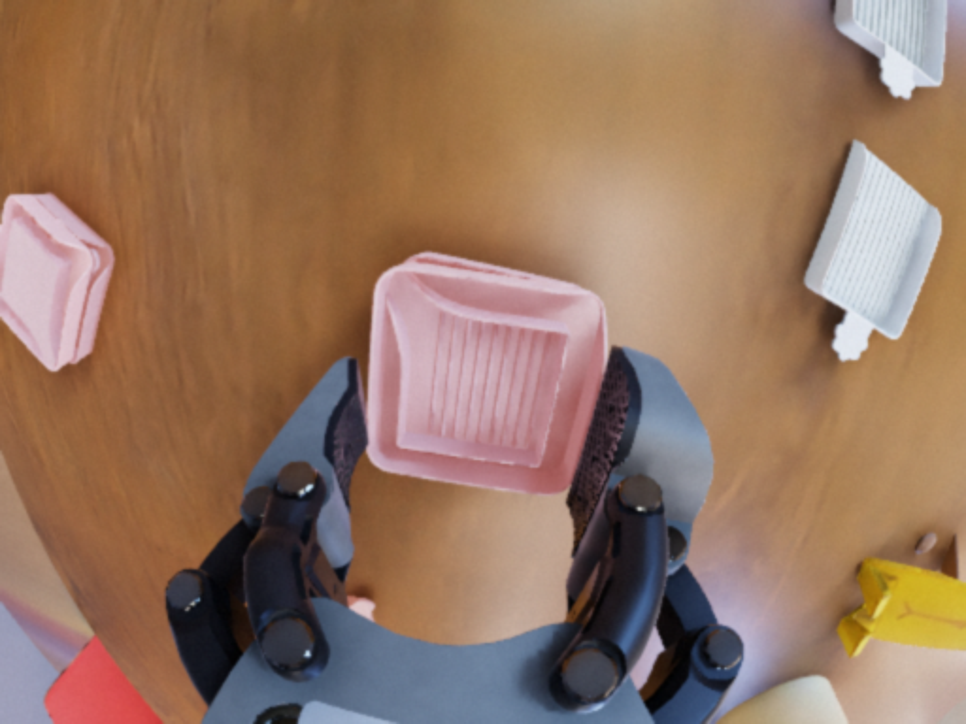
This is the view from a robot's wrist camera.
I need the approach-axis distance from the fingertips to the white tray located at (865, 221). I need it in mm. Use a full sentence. Along the gripper's pointing direction, the white tray located at (865, 221) lies ahead of the fingertips by 45 mm.
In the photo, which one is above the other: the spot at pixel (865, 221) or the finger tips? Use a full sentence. In the photo, the spot at pixel (865, 221) is above the finger tips.
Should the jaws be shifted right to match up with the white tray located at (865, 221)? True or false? true
